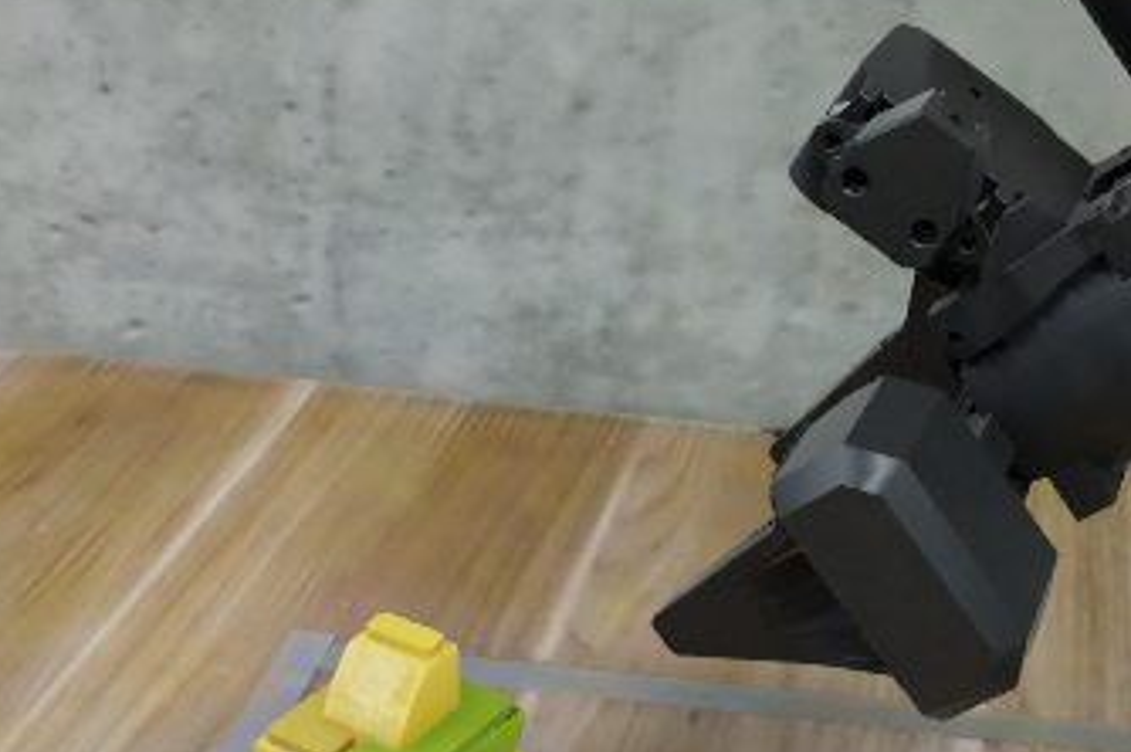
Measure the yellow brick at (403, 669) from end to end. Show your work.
Physical span ≈ 4.0 cm
Opposite edges: (375, 741), (421, 626)
Span in the image = √((421 - 375)² + (741 - 626)²) = 124 px
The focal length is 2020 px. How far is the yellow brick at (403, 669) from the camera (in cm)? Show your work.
Depth = focal length · physical span / span in the image = 2020 · 4.0 / 124 = 65.2 cm
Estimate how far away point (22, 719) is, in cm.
74.9
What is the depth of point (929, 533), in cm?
39.3
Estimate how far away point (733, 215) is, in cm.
97.0
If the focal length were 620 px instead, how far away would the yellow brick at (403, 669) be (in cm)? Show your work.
Depth = focal length · physical span / span in the image = 620 · 4.0 / 124 = 20.0 cm
